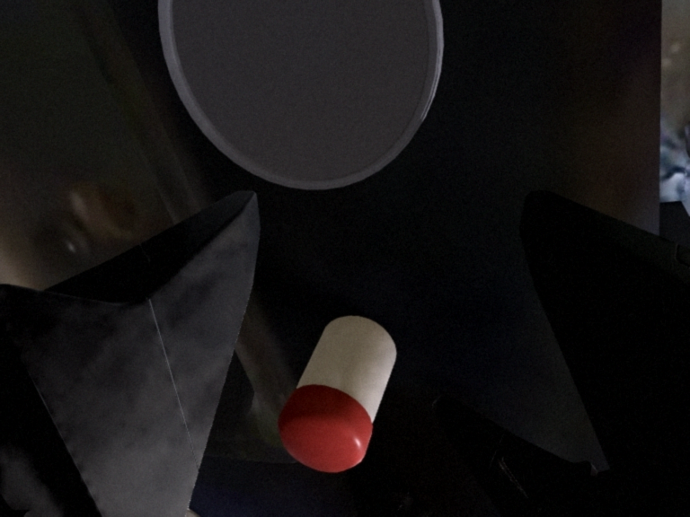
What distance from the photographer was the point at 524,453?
235 millimetres

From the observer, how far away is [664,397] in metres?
0.069

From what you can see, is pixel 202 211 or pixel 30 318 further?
pixel 202 211

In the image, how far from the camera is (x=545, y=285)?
0.100m

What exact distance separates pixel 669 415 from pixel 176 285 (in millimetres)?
71

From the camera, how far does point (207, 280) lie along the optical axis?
0.081 m

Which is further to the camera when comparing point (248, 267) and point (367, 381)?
point (367, 381)

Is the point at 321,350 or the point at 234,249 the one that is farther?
the point at 321,350

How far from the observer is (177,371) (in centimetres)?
7.3

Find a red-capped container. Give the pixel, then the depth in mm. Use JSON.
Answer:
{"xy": [317, 440], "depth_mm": 213}

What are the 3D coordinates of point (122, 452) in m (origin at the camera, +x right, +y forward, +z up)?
(-0.027, 0.060, -0.023)

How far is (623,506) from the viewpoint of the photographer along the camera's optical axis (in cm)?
23.1

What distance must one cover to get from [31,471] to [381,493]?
10.08 inches

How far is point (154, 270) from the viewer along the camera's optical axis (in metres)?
0.070

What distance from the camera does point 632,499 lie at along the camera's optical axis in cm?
7.8

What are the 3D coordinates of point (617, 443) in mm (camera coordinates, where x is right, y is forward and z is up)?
(44, 81, -30)

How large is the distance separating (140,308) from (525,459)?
224mm

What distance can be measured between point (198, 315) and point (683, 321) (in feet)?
0.227
